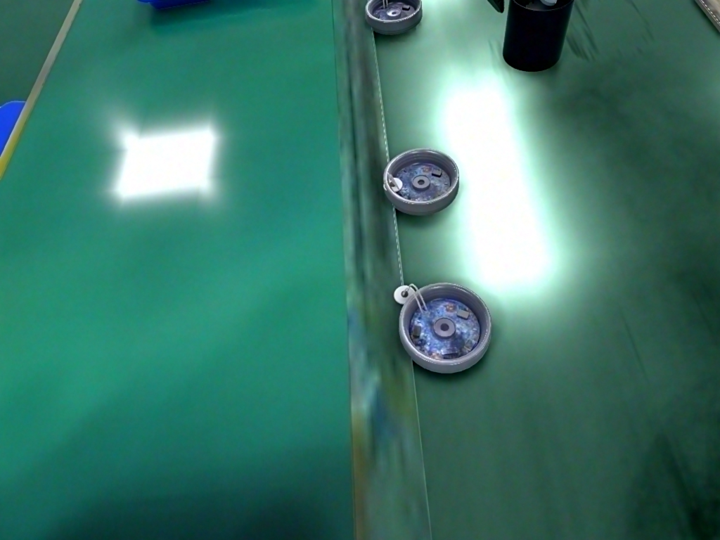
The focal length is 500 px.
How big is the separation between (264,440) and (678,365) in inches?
11.88

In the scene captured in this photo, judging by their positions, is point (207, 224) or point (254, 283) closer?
point (254, 283)

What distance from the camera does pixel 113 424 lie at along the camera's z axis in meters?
0.378

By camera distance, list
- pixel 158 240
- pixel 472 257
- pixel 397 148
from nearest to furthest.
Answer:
pixel 472 257 → pixel 158 240 → pixel 397 148

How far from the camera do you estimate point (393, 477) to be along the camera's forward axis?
332 millimetres

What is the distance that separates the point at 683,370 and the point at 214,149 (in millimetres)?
467

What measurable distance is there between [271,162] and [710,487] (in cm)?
44.3

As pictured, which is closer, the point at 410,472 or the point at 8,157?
the point at 410,472

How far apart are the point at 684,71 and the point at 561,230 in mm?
249

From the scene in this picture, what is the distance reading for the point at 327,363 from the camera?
383 mm

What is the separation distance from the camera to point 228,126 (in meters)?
0.545

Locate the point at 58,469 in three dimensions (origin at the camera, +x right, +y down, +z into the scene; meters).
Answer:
(-0.222, 0.147, 0.365)

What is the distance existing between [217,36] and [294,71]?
141 mm

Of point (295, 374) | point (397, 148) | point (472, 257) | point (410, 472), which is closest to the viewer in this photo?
point (410, 472)

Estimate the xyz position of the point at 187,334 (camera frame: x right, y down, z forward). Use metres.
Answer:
(-0.144, 0.054, 0.412)

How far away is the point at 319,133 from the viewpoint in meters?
0.522

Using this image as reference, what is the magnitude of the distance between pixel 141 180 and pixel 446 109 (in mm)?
328

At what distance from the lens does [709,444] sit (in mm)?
324

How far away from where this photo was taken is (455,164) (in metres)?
0.456

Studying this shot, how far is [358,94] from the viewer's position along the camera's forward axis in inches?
21.41

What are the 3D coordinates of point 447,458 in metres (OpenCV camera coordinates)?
(0.060, 0.129, 0.340)

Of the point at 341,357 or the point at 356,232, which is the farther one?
the point at 356,232

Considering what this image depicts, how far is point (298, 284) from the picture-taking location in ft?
1.394
